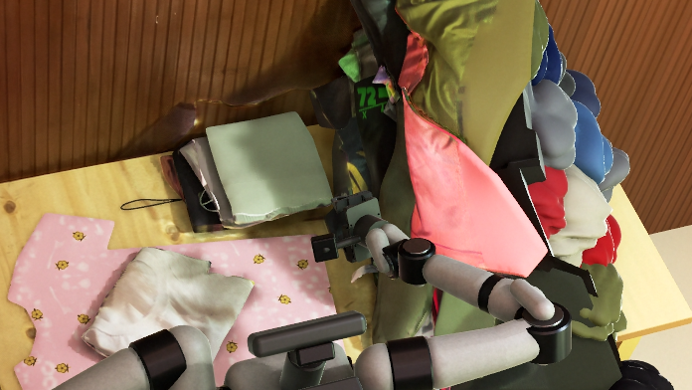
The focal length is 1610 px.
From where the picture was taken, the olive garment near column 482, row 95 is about 9.5 feet away.
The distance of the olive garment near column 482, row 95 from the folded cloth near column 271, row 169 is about 1.5 feet.
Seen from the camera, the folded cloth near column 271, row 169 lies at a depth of 10.2 feet.
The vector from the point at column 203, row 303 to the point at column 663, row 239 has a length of 5.6 feet.
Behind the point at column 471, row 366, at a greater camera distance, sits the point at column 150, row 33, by 1.6 feet.
